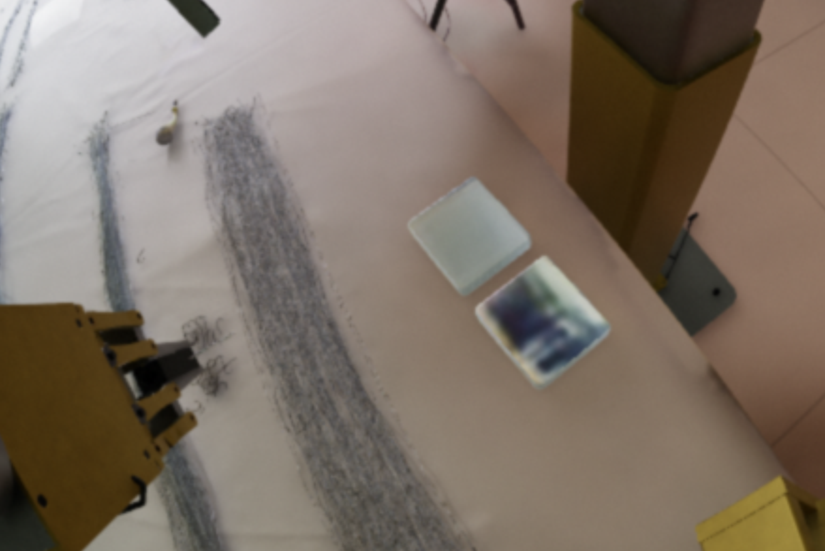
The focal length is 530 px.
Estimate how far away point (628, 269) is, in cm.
39.0
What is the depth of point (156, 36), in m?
0.625
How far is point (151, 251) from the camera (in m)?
0.450
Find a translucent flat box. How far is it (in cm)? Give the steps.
Position in the image: (474, 237)
Endpoints: (434, 261), (505, 208)
Span in the image = sqrt((505 - 434)**2 + (261 - 208)**2) = 89 px
Physical span ~ 6.9 cm
Distance from the camera = focal length * physical span / span in the image = 530 * 6.9 / 89 = 41.1 cm
